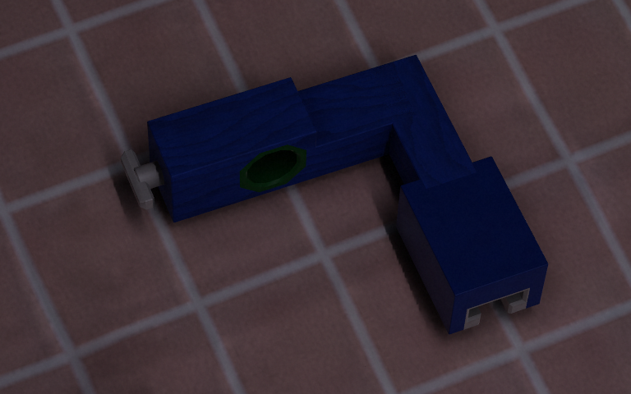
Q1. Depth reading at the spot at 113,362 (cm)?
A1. roughly 60.6cm

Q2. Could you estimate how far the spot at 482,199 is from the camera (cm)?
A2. roughly 60.9cm

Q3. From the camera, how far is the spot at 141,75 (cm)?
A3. roughly 64.4cm

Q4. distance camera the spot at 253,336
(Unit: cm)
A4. roughly 61.3cm

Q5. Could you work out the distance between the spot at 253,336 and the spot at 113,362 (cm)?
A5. roughly 3.9cm

